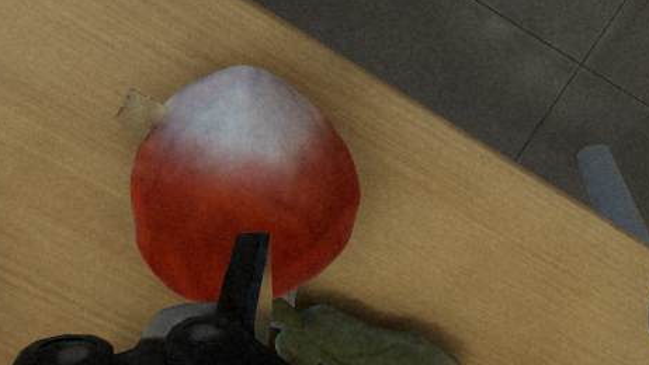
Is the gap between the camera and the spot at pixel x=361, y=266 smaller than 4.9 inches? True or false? false
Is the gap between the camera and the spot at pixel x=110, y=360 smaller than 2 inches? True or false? false
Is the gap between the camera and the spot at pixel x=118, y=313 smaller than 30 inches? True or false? true
